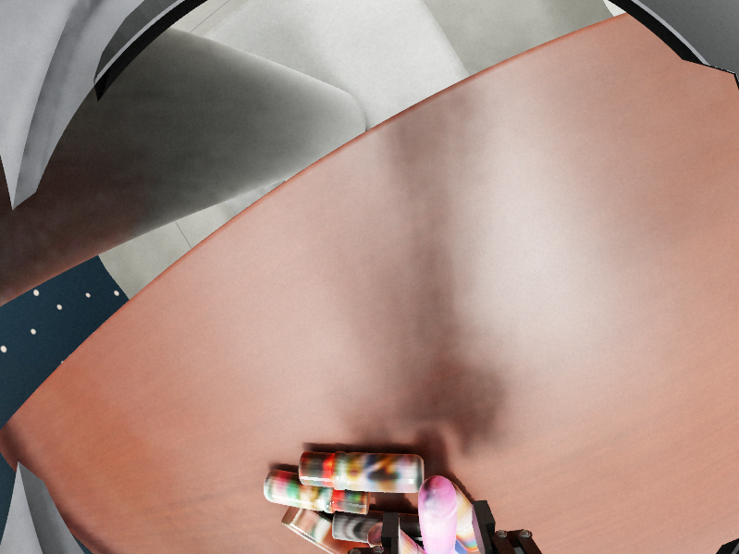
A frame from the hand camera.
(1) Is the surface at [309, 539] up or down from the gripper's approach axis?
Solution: It's down in the gripper's frame.
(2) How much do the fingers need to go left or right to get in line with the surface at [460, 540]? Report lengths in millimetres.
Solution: About 19 mm to the right.
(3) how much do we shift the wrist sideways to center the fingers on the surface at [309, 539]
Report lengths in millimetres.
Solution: About 79 mm to the left.
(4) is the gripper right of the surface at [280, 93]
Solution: Yes.
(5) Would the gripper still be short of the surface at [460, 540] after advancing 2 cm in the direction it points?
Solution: Yes.
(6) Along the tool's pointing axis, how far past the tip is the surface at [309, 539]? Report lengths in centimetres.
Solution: Roughly 4.6 cm.
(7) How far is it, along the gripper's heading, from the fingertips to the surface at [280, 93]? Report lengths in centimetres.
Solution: Close to 12.4 cm.
